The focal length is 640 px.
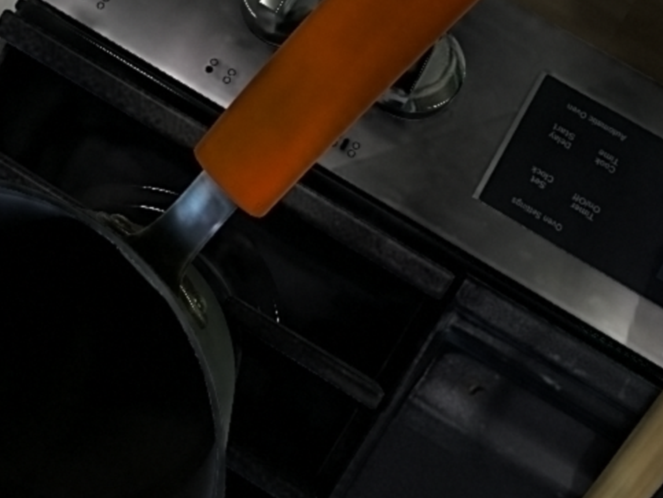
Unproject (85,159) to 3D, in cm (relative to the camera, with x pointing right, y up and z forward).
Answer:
(-13.9, 5.0, 34.8)

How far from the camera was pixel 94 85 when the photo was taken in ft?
0.964

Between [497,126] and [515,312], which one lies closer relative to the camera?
[515,312]

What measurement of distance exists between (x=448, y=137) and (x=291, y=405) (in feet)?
0.548

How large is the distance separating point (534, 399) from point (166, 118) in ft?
0.718

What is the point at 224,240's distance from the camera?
34.8 centimetres

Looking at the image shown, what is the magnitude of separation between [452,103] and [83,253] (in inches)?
7.86

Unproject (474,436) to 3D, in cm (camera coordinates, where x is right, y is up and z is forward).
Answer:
(6.6, -8.8, 31.5)

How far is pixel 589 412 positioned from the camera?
12.35 inches

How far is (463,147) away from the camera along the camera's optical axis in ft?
1.084

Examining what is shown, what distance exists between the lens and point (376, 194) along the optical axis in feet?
1.052

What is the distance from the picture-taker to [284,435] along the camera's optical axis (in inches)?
14.18

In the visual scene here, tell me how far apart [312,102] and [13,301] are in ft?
0.703

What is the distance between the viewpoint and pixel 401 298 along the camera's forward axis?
341 mm

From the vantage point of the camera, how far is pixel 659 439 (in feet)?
1.008

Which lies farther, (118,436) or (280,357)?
(280,357)

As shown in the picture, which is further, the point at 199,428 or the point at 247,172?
the point at 199,428

